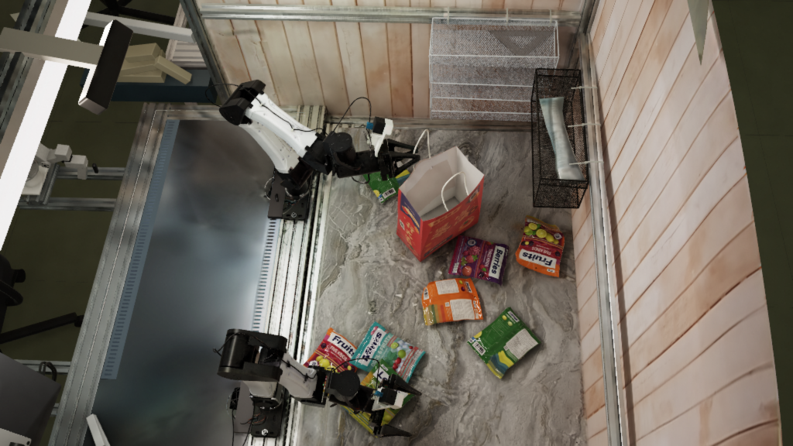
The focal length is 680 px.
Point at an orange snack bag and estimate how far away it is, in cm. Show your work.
Pixel: (453, 297)
Edge pixels: (422, 303), (478, 297)
Size in the image = sqrt((478 - 422)^2 + (303 - 297)^2) = 56 px
True size ≈ 15.3 cm
Depth = focal length * true size / size in the image = 680 * 15.3 / 56 = 185.8 cm
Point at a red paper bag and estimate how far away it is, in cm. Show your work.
Pixel: (447, 206)
Edge pixels: (417, 258), (459, 150)
Size in the image = sqrt((459 - 417)^2 + (258 - 150)^2) = 116 px
True size ≈ 32.0 cm
Depth = focal length * true size / size in the image = 680 * 32.0 / 116 = 187.6 cm
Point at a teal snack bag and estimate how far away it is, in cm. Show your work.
Pixel: (373, 343)
Edge pixels: (362, 340), (413, 370)
Size in the image = sqrt((413 - 362)^2 + (370 - 340)^2) = 59 px
True size ≈ 15.5 cm
Depth = focal length * true size / size in the image = 680 * 15.5 / 59 = 178.6 cm
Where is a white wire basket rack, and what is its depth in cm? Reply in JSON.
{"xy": [467, 87], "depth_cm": 190.6}
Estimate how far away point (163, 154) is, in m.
2.105
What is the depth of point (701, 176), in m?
1.056
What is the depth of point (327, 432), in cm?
169.0
